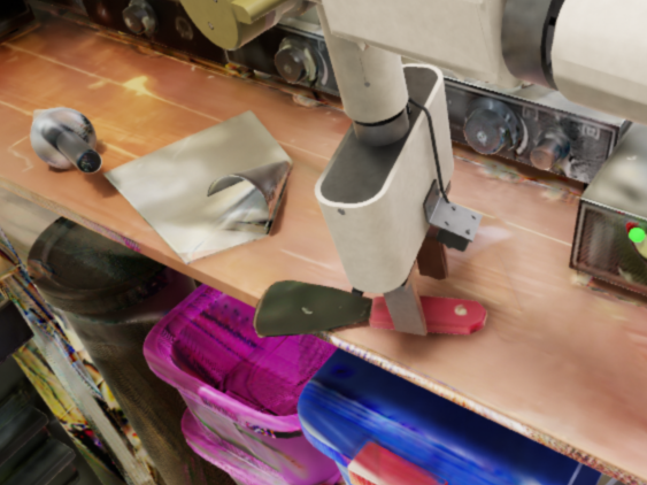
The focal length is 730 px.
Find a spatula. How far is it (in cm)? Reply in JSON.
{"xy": [310, 309], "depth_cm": 64.8}
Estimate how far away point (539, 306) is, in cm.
64.7
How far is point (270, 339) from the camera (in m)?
1.192
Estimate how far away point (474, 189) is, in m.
0.761
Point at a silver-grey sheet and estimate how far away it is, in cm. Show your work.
Location: (221, 200)
Endpoints: (146, 221), (290, 159)
Apparent size = √((290 - 146)² + (221 - 159)²) = 157 px
Real size ≈ 16.3 cm
Distance from the camera = focal length · real size / apparent size = 730 · 16.3 / 157 = 75.8 cm
